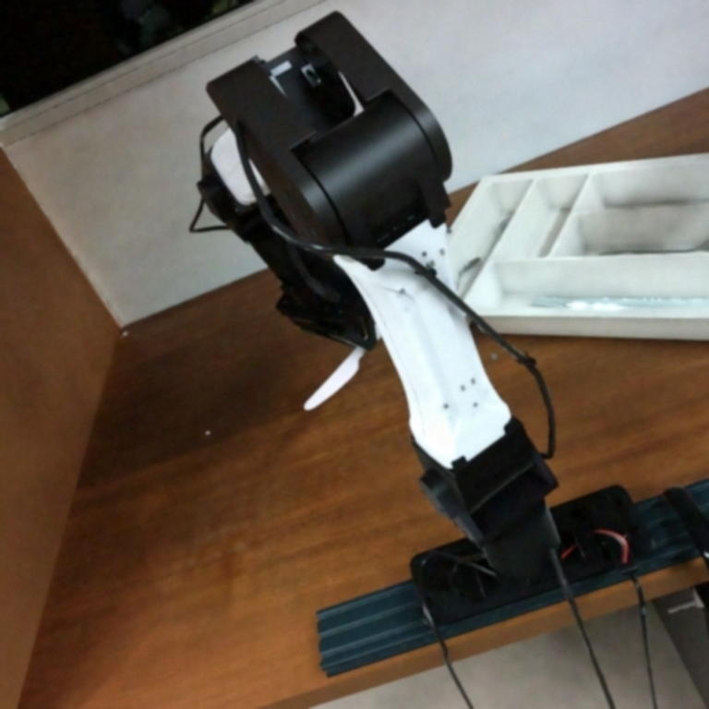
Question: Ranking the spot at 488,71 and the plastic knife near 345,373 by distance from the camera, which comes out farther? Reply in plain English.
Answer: Of the spot at 488,71 and the plastic knife near 345,373, the more remote from the camera is the spot at 488,71.

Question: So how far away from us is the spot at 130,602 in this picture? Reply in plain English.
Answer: From the lens, the spot at 130,602 is about 835 mm away.

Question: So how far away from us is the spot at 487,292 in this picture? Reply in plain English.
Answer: The image puts the spot at 487,292 at a depth of 976 mm.

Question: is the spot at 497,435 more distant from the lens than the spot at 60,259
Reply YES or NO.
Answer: NO

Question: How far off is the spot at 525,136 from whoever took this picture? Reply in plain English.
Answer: The image puts the spot at 525,136 at a depth of 1235 mm.

